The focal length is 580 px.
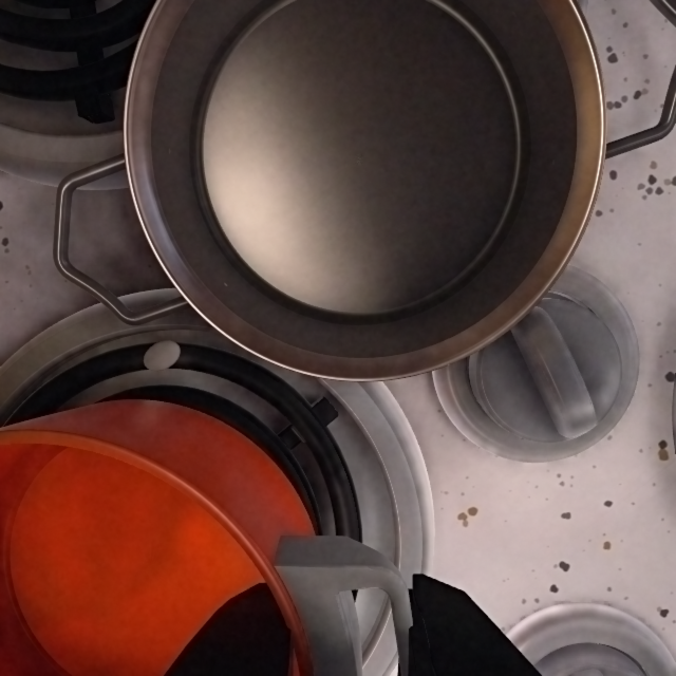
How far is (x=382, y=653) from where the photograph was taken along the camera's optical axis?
0.150 metres

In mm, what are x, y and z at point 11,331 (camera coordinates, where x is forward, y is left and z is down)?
(164, 92, -2)

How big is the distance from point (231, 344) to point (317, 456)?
37mm

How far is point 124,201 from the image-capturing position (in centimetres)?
16.1

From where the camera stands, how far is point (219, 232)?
0.153 meters

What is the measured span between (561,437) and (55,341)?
0.132 meters

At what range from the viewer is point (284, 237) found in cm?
15.3

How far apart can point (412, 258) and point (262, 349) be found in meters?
0.050

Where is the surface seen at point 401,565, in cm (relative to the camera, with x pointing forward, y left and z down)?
(14.9, -1.6, 5.8)

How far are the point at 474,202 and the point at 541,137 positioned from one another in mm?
22

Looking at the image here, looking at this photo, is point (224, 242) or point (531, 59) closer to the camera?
point (531, 59)

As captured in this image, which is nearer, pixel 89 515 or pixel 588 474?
pixel 89 515

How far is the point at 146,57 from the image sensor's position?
116mm

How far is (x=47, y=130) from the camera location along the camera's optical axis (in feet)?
0.505

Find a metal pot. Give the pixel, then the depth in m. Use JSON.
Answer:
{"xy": [369, 256], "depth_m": 0.154}

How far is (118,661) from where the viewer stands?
134 mm

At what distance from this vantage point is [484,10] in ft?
0.440

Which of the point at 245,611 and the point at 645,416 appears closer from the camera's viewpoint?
the point at 245,611
